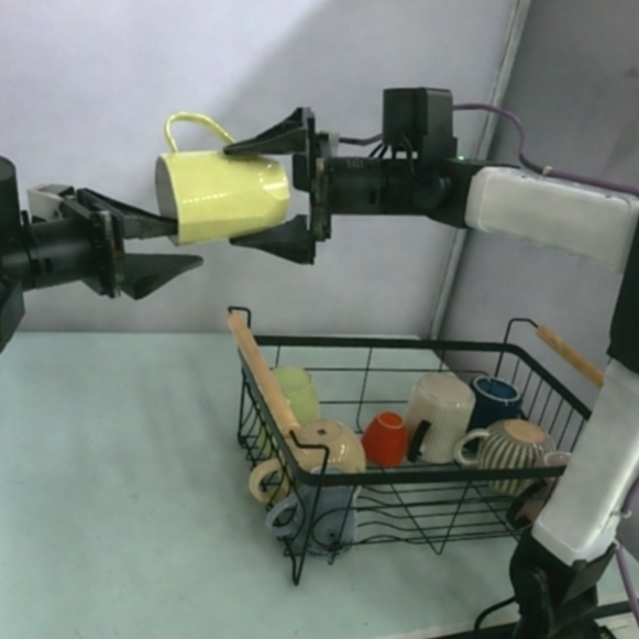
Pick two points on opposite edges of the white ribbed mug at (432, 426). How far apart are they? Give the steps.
True span ~ 12.5 cm
Opposite edges: (422, 460), (450, 375)
Span in pixels = sqrt((450 - 422)**2 + (460 - 375)**2) = 89 px
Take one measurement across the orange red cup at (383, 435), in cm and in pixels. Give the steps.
True span ~ 7.3 cm
Opposite edges: (383, 411), (383, 466)
Span in pixels = 466 - 411 = 55 px
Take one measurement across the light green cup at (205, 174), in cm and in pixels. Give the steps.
True span ~ 12.4 cm
Opposite edges: (155, 183), (280, 163)
Span in pixels = sqrt((280 - 155)**2 + (183 - 163)**2) = 127 px
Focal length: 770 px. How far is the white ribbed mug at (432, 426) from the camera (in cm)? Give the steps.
Depth = focal length * true span / span in pixels = 770 * 12.5 / 89 = 108.1 cm
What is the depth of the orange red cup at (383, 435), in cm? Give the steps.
Depth = focal length * true span / span in pixels = 770 * 7.3 / 55 = 102.2 cm
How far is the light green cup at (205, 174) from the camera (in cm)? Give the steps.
Depth = focal length * true span / span in pixels = 770 * 12.4 / 127 = 75.2 cm
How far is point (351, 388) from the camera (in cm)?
125.2
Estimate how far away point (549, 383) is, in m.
1.071
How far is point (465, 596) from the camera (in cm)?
88.0
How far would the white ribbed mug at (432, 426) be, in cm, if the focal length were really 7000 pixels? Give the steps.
Depth = focal length * true span / span in pixels = 7000 * 12.5 / 89 = 983.1 cm
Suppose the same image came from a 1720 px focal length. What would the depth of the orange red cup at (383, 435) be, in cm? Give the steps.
Depth = focal length * true span / span in pixels = 1720 * 7.3 / 55 = 228.3 cm
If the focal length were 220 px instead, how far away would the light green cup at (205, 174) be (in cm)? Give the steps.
Depth = focal length * true span / span in pixels = 220 * 12.4 / 127 = 21.5 cm
